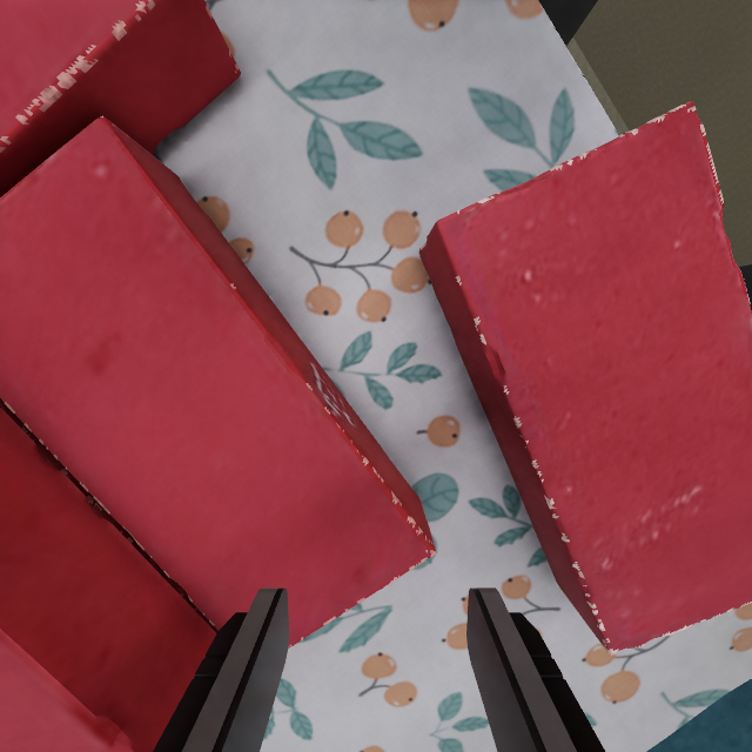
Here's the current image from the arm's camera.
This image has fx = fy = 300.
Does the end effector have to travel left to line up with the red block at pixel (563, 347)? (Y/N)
N
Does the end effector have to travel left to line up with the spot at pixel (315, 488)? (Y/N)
Y
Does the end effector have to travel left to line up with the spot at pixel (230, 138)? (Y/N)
Y
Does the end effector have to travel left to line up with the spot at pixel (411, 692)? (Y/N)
N
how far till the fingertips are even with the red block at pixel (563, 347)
Around 6.1 cm
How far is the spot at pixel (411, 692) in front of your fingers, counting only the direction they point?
Around 11.0 cm
